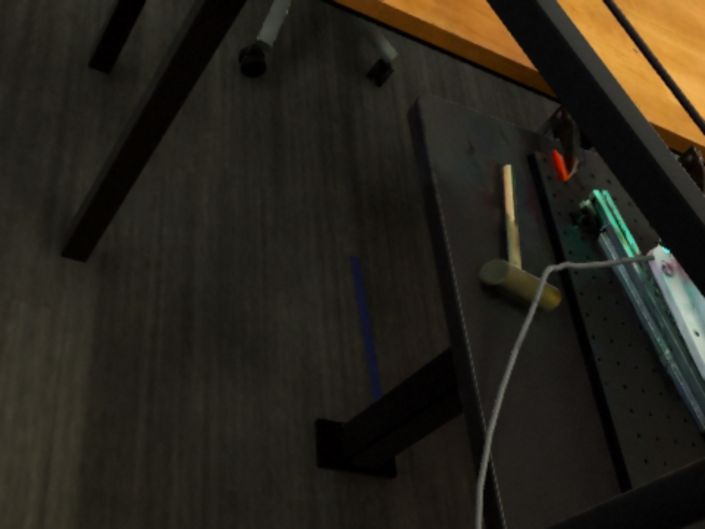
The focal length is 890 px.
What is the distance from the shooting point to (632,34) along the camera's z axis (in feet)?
1.690

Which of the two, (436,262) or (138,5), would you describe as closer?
(436,262)

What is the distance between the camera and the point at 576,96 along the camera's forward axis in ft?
1.797

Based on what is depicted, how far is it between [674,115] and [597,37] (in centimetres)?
15.4

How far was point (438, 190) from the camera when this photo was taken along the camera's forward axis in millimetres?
914

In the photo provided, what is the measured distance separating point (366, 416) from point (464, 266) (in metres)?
0.699

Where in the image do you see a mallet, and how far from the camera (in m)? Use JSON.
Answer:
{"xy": [511, 276], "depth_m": 0.855}

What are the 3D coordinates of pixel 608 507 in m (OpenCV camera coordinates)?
(0.173, 0.164, 0.611)

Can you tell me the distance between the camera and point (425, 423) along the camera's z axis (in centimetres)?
143.1

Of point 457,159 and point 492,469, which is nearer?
point 492,469

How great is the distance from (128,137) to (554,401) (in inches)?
28.31

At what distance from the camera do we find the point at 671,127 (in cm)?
125.2

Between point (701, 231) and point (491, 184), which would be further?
point (491, 184)

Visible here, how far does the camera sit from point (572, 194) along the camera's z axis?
3.354 ft

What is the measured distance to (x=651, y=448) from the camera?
2.826 feet

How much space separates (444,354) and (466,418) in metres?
0.573

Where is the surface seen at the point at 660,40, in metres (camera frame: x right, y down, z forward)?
(0.469, -0.342, 1.388)

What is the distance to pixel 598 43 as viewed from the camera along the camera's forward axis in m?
1.268
